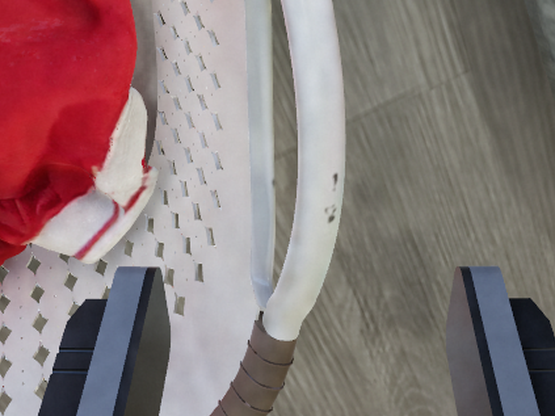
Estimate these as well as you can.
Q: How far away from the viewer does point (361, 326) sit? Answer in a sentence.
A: Point (361, 326) appears at a camera distance of 419 mm.
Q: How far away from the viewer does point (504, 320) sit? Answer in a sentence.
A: Point (504, 320) appears at a camera distance of 127 mm.
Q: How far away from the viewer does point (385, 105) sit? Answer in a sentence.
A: Point (385, 105) appears at a camera distance of 361 mm.
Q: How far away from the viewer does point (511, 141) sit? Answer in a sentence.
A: Point (511, 141) appears at a camera distance of 388 mm.
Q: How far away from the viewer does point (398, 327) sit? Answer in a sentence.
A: Point (398, 327) appears at a camera distance of 426 mm.
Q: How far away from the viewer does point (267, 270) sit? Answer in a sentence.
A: Point (267, 270) appears at a camera distance of 215 mm.
